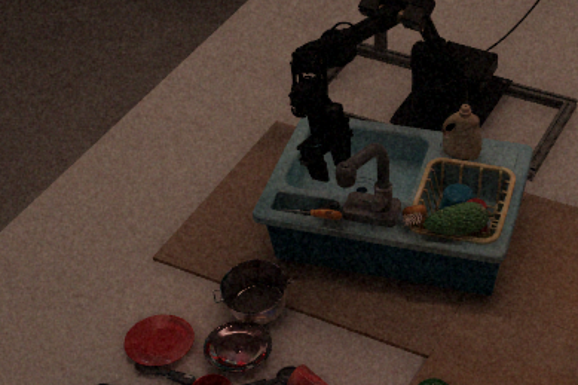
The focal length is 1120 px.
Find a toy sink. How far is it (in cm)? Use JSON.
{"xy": [373, 210], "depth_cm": 168.6}
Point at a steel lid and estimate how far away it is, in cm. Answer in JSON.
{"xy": [247, 338], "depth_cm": 166.9}
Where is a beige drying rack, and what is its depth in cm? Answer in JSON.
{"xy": [467, 238], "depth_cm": 165.1}
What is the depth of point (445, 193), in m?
1.75
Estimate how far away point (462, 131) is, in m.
1.76
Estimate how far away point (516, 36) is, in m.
2.26
